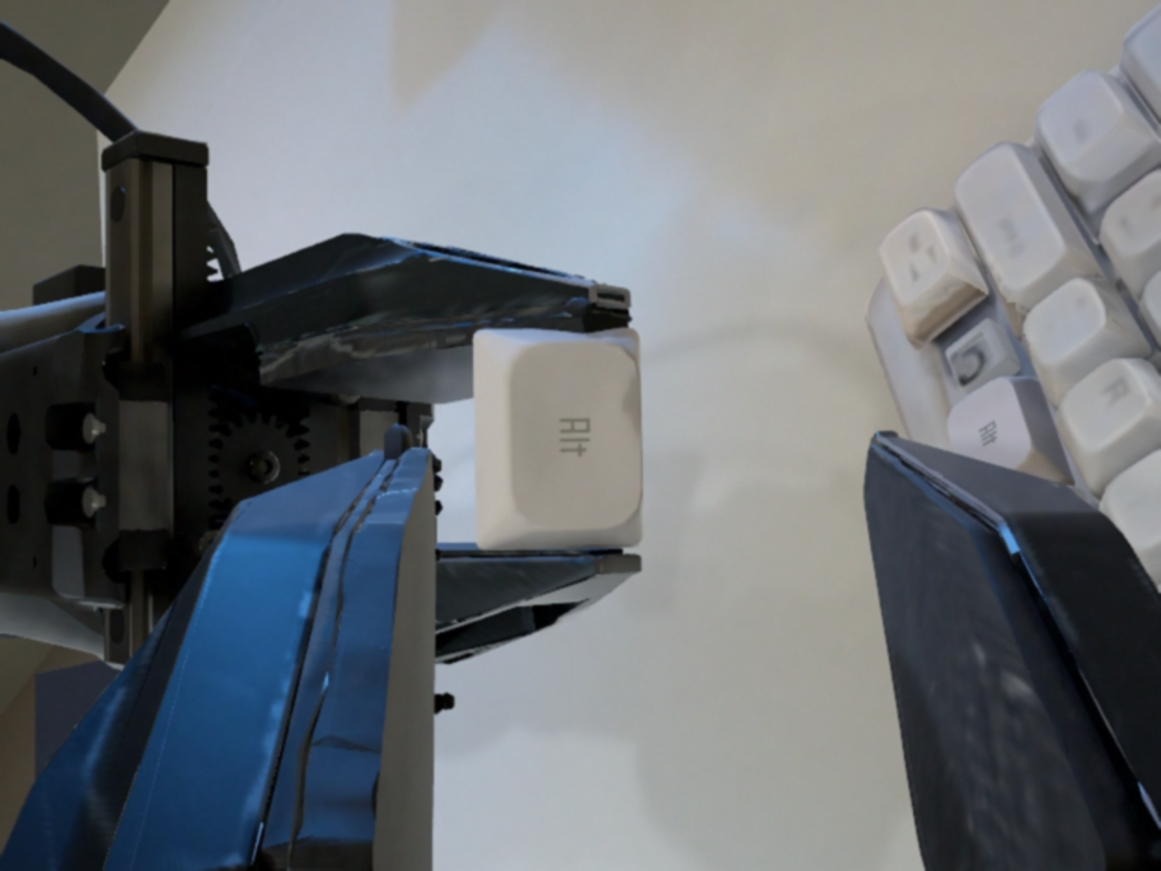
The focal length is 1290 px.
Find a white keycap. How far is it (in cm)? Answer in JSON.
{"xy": [588, 492], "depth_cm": 12.9}
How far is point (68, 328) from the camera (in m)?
0.200
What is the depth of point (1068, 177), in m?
0.226
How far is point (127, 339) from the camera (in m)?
0.181
